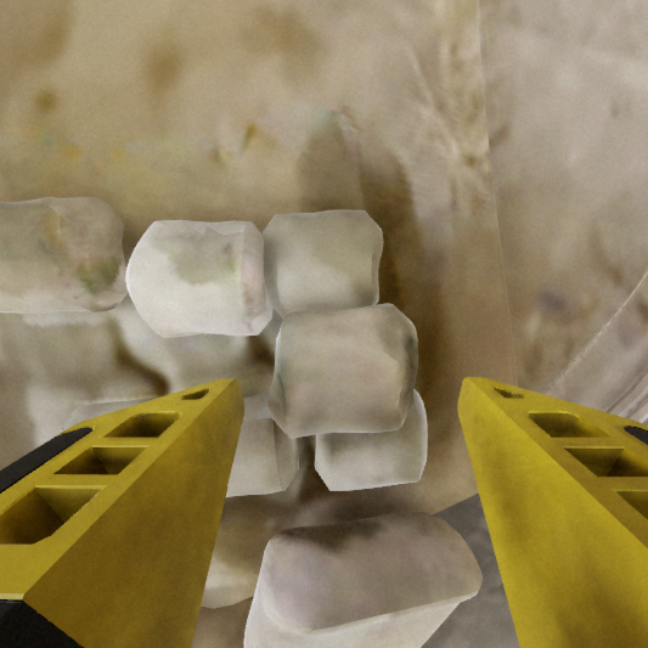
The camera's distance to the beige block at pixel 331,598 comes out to 0.119 m.
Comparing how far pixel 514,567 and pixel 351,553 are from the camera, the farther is pixel 351,553.
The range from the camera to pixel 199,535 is 0.078 m.
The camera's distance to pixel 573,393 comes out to 0.164 m.
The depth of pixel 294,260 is 0.110 m.
